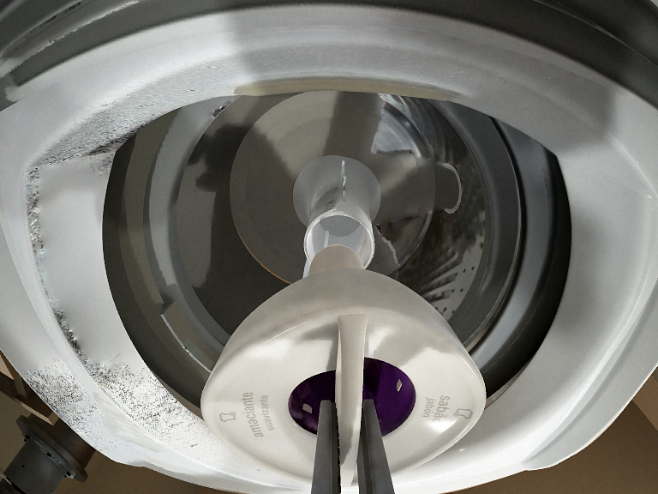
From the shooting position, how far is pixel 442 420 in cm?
11.9

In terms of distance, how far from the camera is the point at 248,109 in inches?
19.59

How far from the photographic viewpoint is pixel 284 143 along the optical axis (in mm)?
626

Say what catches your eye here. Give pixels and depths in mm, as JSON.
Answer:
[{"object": "white plastic container", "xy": [344, 346], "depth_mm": 88}]

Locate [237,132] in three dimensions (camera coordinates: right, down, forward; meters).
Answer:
(-0.187, -0.234, 0.551)

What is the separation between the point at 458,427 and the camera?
116 millimetres

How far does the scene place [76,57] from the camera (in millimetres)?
88

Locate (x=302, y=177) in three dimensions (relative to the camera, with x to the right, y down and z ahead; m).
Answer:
(-0.058, -0.150, 0.618)

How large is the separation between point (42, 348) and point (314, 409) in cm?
27.3

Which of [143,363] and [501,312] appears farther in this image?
[501,312]

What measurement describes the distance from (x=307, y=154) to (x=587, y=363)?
0.603m

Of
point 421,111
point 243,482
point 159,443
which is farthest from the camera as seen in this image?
point 421,111

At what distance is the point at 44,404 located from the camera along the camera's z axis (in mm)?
222

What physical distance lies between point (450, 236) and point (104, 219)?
1.861 ft

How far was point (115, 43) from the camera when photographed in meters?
0.089

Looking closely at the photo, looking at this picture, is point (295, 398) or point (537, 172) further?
point (537, 172)

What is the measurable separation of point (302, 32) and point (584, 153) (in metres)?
0.199

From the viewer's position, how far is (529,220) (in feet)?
0.839
